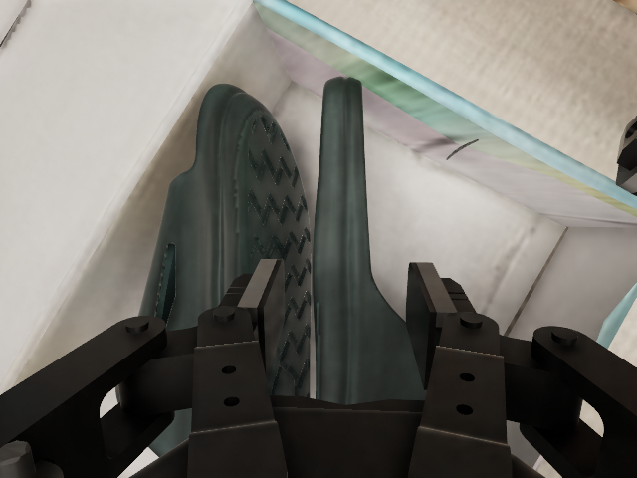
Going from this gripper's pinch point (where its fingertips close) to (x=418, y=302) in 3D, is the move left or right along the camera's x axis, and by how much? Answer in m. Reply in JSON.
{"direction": "right", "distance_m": 0.019}

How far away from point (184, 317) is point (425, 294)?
0.338 ft

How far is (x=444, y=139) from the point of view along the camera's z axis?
0.803 feet

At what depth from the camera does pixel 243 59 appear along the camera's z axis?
0.750 ft

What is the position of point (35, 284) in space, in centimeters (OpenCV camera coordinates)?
(-12.1, 1.9, 21.5)

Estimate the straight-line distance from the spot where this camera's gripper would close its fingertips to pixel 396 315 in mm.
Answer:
50

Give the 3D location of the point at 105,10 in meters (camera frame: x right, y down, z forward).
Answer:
(-0.111, -0.119, 0.262)

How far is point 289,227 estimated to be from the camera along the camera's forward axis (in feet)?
0.834

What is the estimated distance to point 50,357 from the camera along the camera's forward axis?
8.74 inches

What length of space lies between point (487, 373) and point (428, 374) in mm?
42

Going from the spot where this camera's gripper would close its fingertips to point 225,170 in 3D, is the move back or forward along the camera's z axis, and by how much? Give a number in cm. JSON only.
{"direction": "forward", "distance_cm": 4.1}

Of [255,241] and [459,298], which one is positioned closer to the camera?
[459,298]

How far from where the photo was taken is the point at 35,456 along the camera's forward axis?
82mm

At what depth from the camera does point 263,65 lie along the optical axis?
0.827 feet

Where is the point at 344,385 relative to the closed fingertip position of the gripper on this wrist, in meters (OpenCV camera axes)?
(0.002, 0.039, 0.038)

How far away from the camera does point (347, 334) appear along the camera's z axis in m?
0.198

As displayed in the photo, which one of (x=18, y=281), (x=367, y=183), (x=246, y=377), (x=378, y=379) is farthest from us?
(x=367, y=183)

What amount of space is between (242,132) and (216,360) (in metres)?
0.133

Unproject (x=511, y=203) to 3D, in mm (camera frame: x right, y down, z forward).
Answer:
(113, -21, 296)

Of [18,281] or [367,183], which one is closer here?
[18,281]

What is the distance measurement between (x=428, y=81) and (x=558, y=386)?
13.5 centimetres

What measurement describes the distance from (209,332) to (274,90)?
8.03 inches

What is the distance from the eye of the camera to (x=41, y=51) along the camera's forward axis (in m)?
0.283

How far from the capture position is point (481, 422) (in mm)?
74

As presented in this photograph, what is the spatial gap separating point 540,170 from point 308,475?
0.179 m

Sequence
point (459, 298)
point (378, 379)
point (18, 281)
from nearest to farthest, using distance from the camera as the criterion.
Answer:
point (459, 298), point (378, 379), point (18, 281)
